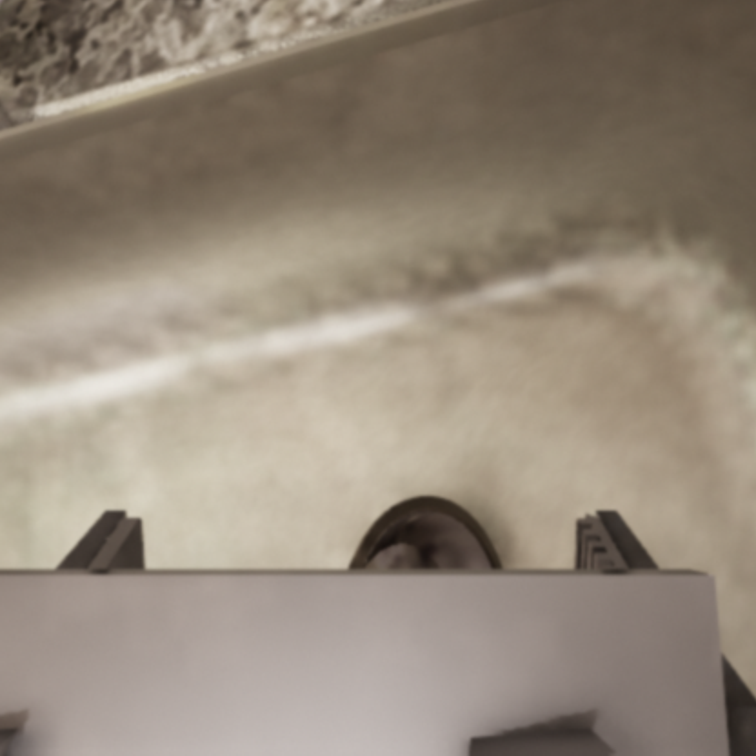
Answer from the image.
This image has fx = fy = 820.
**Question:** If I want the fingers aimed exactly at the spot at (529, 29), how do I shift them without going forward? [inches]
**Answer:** Right: 1.4 inches / up: 3.6 inches

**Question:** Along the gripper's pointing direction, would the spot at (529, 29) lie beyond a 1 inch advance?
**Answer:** Yes

